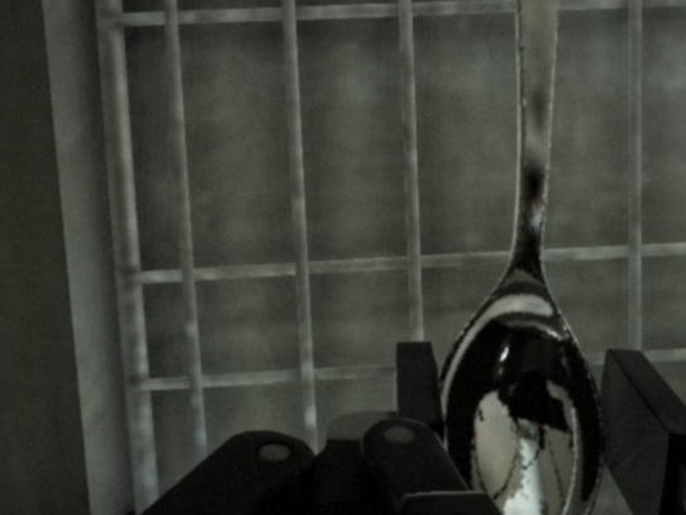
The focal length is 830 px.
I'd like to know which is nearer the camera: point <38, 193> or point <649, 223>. point <38, 193>
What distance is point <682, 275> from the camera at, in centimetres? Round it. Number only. 22
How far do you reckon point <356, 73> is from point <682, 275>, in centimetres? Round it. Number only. 10
